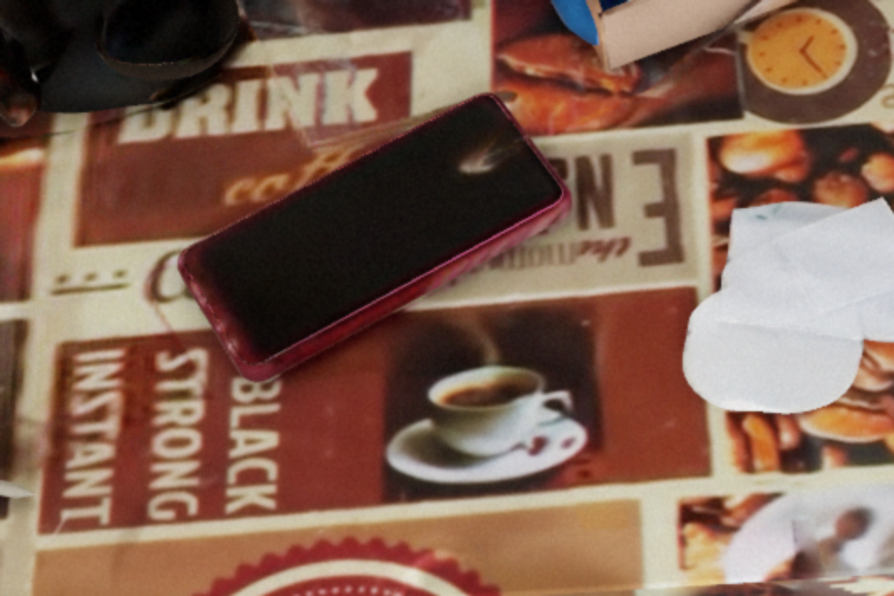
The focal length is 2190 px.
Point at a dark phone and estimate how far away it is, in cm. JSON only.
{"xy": [405, 244], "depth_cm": 93.3}
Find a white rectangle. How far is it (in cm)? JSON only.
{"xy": [779, 289], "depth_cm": 90.8}
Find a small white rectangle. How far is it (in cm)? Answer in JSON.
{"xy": [836, 244], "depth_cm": 91.7}
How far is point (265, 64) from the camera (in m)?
1.008
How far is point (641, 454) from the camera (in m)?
0.883
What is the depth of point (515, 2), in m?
1.010
